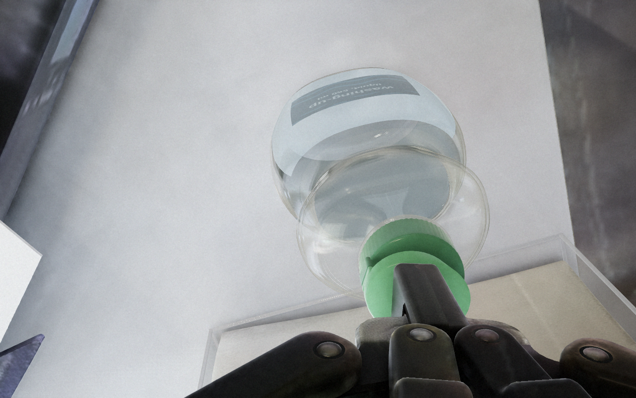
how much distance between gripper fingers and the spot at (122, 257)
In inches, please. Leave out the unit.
11.4

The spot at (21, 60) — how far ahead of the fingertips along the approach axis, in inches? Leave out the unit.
6.3

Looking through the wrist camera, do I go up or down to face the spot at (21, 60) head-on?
up

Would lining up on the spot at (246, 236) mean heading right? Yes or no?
No

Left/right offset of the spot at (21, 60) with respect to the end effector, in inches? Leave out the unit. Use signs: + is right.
-6.3

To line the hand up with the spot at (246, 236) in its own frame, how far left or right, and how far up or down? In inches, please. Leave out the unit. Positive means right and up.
[-2.5, -2.8]

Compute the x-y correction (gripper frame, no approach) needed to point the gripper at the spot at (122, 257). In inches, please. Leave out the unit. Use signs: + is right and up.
[-5.6, -3.3]

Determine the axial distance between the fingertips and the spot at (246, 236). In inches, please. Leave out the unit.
9.3

